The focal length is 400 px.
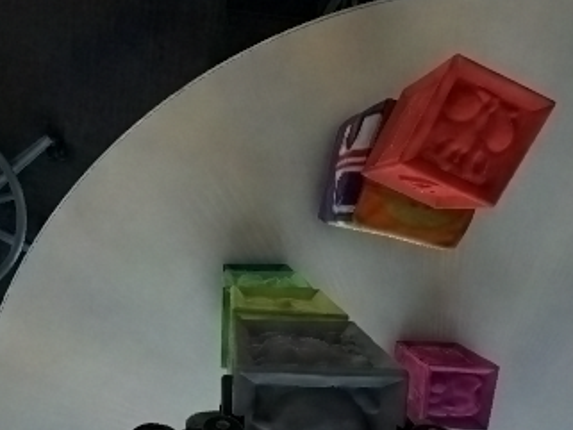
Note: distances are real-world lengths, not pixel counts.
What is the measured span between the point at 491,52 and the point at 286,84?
0.154 meters

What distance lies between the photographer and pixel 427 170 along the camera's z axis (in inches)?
8.85

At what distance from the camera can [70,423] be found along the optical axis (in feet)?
1.036

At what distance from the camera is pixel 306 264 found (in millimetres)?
353

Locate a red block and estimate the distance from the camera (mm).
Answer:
(438, 154), 228 mm

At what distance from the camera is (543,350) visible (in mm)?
392

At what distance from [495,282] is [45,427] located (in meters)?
0.426

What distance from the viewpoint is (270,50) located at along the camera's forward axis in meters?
0.344

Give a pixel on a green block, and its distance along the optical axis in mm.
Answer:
[257,281], 264 mm

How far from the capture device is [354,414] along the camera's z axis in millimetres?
125

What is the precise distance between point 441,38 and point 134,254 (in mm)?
289

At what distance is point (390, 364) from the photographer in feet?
0.430

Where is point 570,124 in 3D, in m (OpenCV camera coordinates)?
(0.204, -0.058, 0.387)

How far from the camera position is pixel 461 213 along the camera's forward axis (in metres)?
0.287

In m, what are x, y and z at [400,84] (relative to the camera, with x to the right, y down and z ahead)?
(0.075, -0.090, 0.363)

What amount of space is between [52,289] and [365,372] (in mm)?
300
